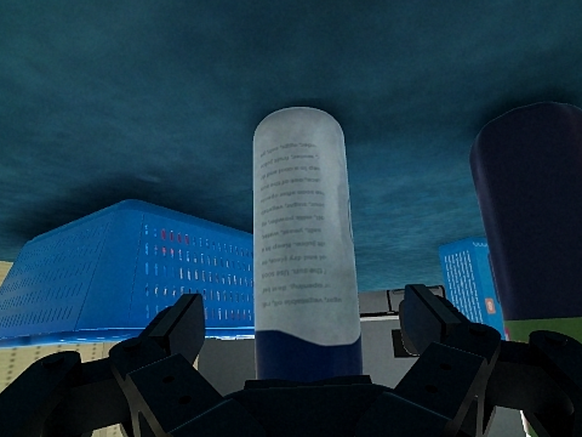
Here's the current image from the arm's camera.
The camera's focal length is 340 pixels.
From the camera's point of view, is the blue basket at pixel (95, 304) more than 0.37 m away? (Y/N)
N
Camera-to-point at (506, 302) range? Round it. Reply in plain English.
The distance between the camera and the point at (506, 302) comes out to 0.16 m.
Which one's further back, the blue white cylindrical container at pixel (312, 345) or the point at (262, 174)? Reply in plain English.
Looking at the blue white cylindrical container at pixel (312, 345) and the point at (262, 174), the one further back is the point at (262, 174).
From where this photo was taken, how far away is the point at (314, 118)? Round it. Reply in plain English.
Looking through the camera, the point at (314, 118) is about 0.17 m away.
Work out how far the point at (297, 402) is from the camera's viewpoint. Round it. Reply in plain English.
Along the camera's viewing axis, the point at (297, 402) is 0.08 m out.
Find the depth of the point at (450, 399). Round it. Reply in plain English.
The point at (450, 399) lies at roughly 0.06 m from the camera.
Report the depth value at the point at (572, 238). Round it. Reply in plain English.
The point at (572, 238) is at a depth of 0.14 m.
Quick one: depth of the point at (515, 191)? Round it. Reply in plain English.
The z-distance from the camera to the point at (515, 191) is 0.16 m.
